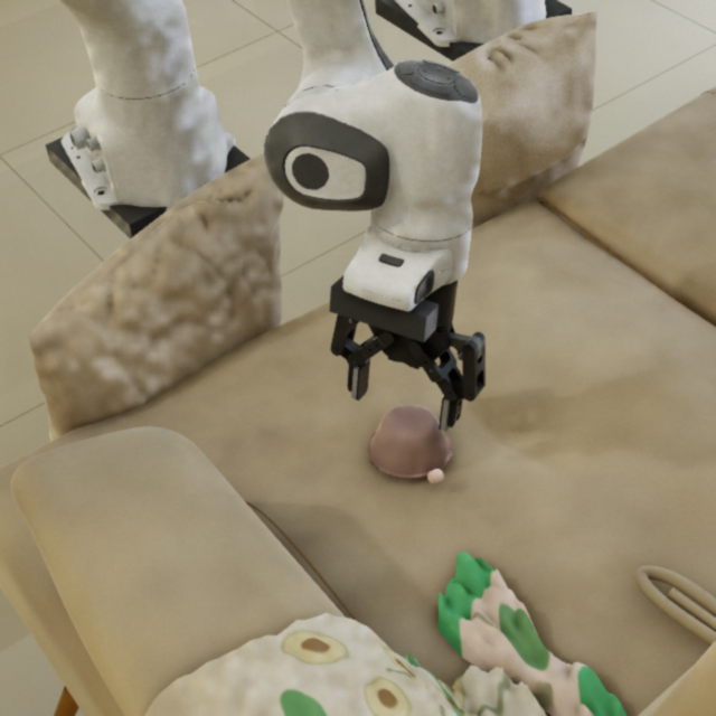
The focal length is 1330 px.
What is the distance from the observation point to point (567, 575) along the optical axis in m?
1.157

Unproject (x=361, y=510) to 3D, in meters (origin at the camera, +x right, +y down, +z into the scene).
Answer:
(0.004, 0.141, 1.227)

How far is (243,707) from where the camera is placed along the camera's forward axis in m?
0.868

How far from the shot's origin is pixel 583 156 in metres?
2.243

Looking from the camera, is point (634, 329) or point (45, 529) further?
point (634, 329)

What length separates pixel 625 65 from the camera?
7.964ft

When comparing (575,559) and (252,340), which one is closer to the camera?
(575,559)

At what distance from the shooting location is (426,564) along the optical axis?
1.176 m

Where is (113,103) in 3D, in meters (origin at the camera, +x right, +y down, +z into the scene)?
(-0.263, -0.273, 1.429)

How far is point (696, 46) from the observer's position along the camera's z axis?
2456mm

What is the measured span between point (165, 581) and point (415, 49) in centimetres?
173.2

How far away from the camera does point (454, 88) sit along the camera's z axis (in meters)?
1.064

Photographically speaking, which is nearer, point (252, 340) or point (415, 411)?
point (415, 411)

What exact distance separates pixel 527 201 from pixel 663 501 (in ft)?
1.758

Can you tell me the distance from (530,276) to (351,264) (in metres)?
0.409

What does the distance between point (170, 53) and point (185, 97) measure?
0.060m

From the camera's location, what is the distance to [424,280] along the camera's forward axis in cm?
110.4
